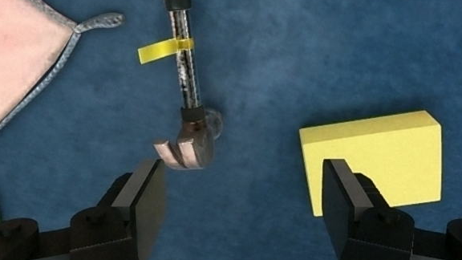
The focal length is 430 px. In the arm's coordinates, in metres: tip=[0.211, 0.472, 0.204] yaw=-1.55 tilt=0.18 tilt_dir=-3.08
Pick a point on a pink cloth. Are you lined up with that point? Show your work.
Pink cloth: pixel (40, 35)
Spot straight below the gripper: (244, 40)
Offset right in the image ≈ -0.146 m
Offset up in the image ≈ 0.007 m
Image right, in the arm's axes = (cos(yaw), sin(yaw)) = (cos(-1.55), sin(-1.55)) = (0.021, -1.000)
Image up, in the arm's axes = (-sin(yaw), cos(yaw)) = (1.000, 0.021)
Move = offset right · image right + offset up · image up = -0.146 · (0.021, -1.000) + 0.007 · (1.000, 0.021) = (0.004, 0.146) m
Target = tip + move = (0.211, 0.472) + (0.004, 0.146) = (0.215, 0.618) m
Distance to move = √(0.004² + 0.146²) = 0.146 m
Lined up (within 0.02 m)? 0.146 ≥ 0.02, so no
